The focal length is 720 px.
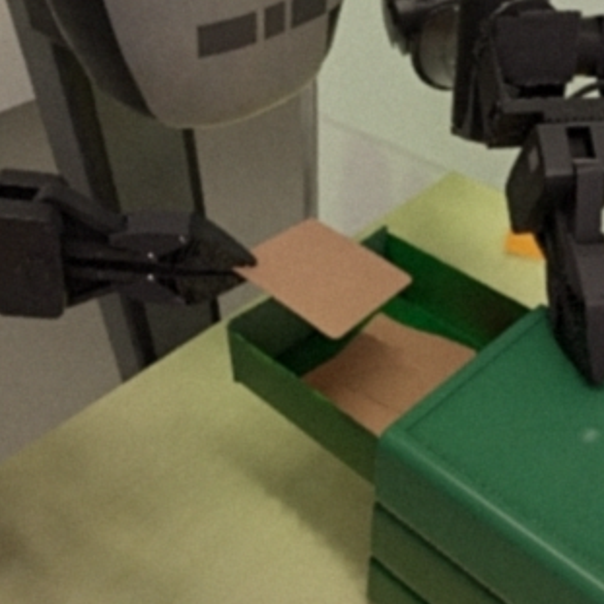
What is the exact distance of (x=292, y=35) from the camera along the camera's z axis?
0.617m

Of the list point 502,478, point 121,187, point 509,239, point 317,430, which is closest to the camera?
point 502,478

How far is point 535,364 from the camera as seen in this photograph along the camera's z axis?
490 millimetres

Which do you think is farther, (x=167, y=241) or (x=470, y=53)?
(x=470, y=53)

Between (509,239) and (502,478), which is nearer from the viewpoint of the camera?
(502,478)

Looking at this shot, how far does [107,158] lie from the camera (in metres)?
0.827

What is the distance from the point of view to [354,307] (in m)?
0.489

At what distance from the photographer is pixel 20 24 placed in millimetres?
769

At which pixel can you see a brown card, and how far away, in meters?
[344, 294], 0.498 meters

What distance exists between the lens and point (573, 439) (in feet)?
1.433

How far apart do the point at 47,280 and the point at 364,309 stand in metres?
0.207

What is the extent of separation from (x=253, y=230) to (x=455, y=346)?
177.8 cm

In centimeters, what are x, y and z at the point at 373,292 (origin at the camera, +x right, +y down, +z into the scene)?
(5.1, -0.5, 50.6)

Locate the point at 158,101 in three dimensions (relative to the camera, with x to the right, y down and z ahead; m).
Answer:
(-0.114, -0.156, 0.598)

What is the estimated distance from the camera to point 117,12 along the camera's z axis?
540 millimetres

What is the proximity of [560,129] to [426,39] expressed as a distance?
0.327 m

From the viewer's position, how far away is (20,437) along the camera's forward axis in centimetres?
169.3

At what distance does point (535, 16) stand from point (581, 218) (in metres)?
0.161
